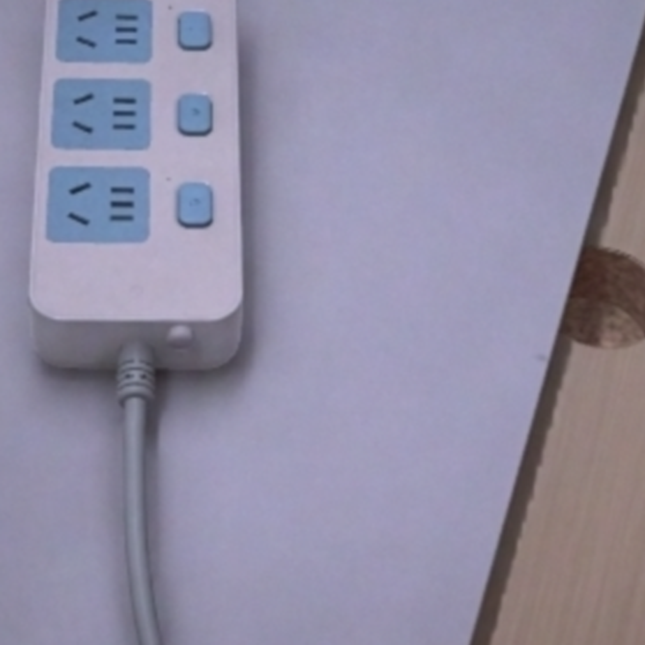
How much farther the white power strip at [125, 33] is than the spot at [280, 565] from the camera: 9.8 cm.
The spot at [19, 294] sits 70.1 cm from the camera.
Along the camera's viewing axis, the spot at [583, 49] is 79.3 cm out.
Of the spot at [234, 477] and the spot at [599, 336], the more distant from the viewpoint is the spot at [599, 336].
The distance of the white power strip at [125, 33] from the spot at [583, 49] is about 17.9 cm.
Relative to the camera, the spot at [292, 58] is deeper than the spot at [86, 299] by 11.5 cm.
The straight-line distance between the spot at [86, 299] and the spot at [292, 58] is 16.1 cm.
